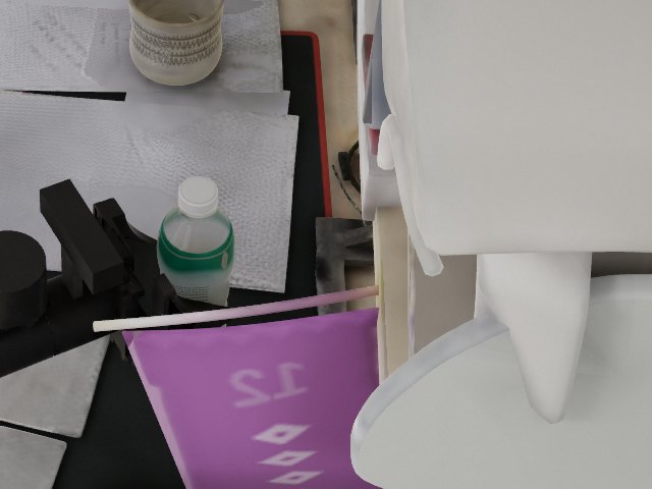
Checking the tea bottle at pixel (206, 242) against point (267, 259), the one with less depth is the tea bottle at pixel (206, 242).
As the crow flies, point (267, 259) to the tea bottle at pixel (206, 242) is 23 cm.
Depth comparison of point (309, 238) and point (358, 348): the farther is point (309, 238).
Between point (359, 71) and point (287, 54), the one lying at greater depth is point (287, 54).
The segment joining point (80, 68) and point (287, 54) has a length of 20 cm.
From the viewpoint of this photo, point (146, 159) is 176 cm away.
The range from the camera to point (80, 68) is 183 cm.
